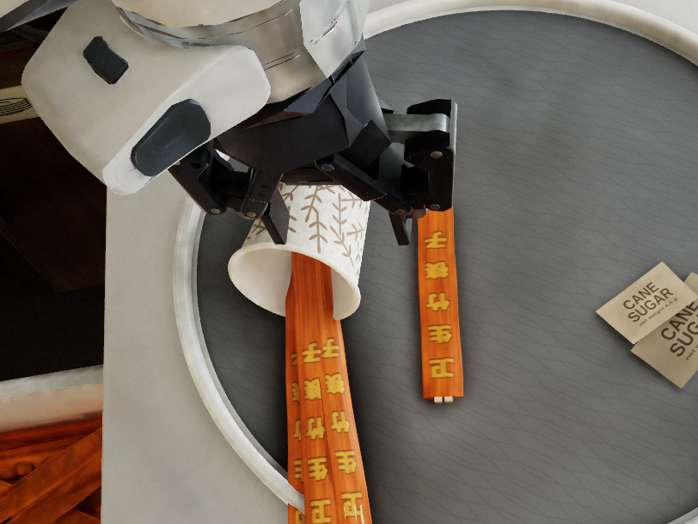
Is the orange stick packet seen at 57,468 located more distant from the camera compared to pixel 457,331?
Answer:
Yep.
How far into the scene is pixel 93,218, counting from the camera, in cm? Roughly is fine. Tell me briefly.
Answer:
The z-distance from the camera to pixel 93,218 is 135cm.
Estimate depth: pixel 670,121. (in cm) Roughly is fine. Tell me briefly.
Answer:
Pixel 670,121 sits 64cm from the camera.
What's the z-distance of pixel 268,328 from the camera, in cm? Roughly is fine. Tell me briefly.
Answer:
The estimated depth of pixel 268,328 from the camera is 60cm.
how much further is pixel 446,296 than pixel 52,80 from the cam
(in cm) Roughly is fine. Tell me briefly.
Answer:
The additional distance from the camera to pixel 446,296, beyond pixel 52,80, is 29cm.
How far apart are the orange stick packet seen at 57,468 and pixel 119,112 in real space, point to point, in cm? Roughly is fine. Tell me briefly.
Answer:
As the crow flies, the orange stick packet seen at 57,468 to pixel 119,112 is 52cm.
